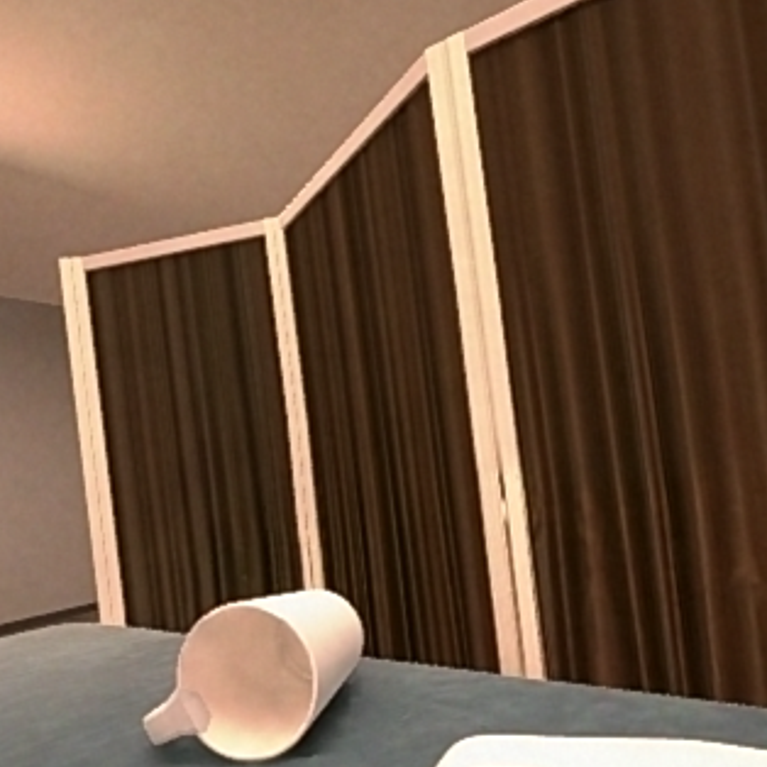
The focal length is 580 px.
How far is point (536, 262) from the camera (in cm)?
74.9
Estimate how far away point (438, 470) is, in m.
0.870
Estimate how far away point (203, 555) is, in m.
1.251
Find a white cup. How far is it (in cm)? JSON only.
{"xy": [272, 650], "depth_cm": 39.6}
